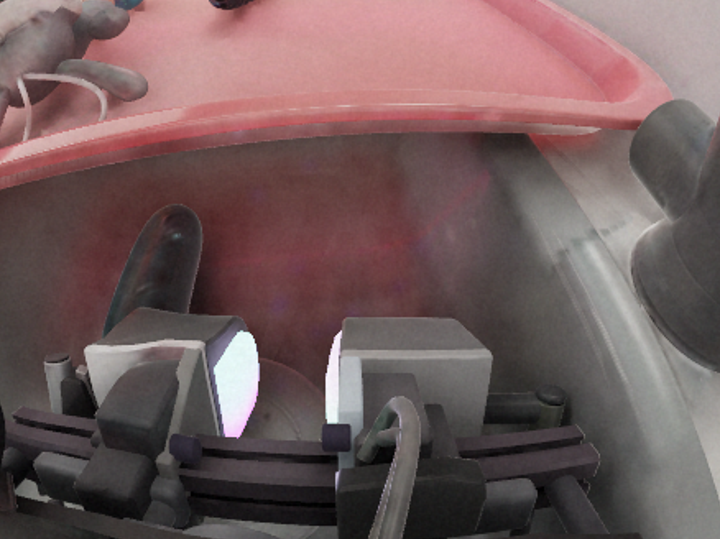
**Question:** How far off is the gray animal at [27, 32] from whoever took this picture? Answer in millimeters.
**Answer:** 77

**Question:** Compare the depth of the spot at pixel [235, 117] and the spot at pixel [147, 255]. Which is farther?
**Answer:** spot at pixel [147, 255]

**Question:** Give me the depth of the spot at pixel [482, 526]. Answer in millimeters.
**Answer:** 47

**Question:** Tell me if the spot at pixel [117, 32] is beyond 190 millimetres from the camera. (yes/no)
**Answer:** no

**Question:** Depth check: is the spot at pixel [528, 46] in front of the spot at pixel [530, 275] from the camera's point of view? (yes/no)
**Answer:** no

